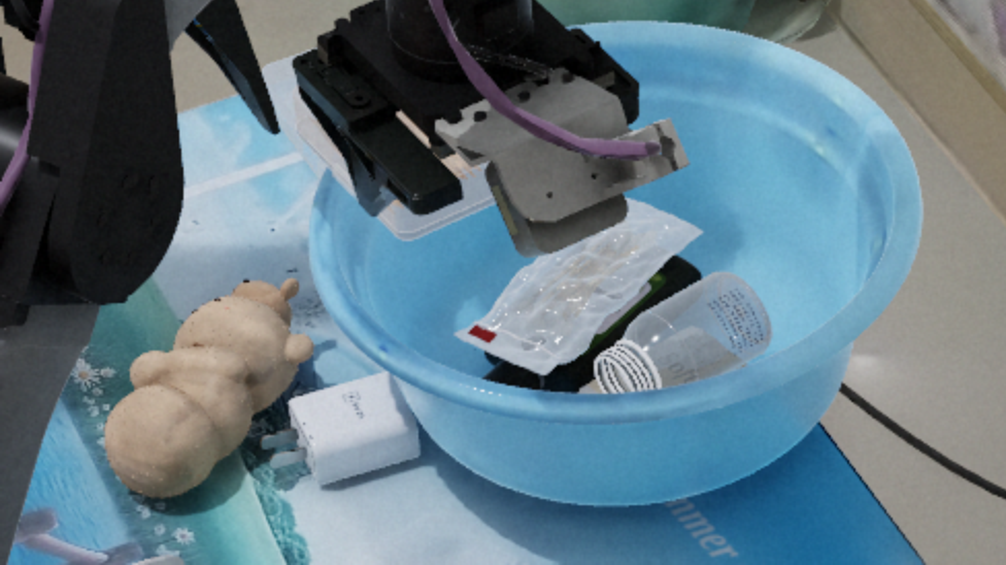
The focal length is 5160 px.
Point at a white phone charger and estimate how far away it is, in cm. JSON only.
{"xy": [355, 431], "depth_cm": 218.8}
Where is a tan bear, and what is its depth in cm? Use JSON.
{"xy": [242, 330], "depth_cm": 221.4}
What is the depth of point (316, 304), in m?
2.293
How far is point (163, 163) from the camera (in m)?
1.810
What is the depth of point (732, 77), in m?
2.269
